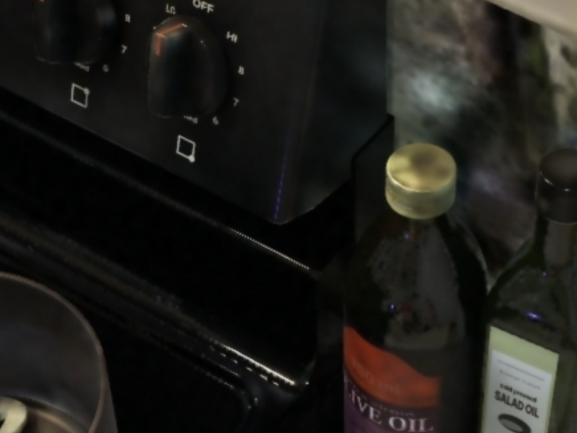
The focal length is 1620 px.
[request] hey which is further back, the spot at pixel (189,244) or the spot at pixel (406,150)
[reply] Of the spot at pixel (189,244) and the spot at pixel (406,150), the one farther from the camera is the spot at pixel (189,244).
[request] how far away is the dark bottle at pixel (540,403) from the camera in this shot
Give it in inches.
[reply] Measured from the camera, the dark bottle at pixel (540,403) is 33.7 in away.
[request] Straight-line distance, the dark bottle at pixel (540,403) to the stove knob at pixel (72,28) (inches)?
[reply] The Euclidean distance from the dark bottle at pixel (540,403) to the stove knob at pixel (72,28) measures 12.4 in.
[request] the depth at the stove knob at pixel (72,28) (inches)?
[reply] The stove knob at pixel (72,28) appears at a camera distance of 33.4 in.
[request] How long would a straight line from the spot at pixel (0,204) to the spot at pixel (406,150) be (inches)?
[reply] The vector from the spot at pixel (0,204) to the spot at pixel (406,150) has a length of 13.5 in.
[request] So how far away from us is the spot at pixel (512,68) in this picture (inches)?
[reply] Along the camera's viewing axis, the spot at pixel (512,68) is 32.7 in out.
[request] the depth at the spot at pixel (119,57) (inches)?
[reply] The image puts the spot at pixel (119,57) at a depth of 33.8 in.
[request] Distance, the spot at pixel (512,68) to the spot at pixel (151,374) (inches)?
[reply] The spot at pixel (512,68) and the spot at pixel (151,374) sit about 11.7 in from each other.
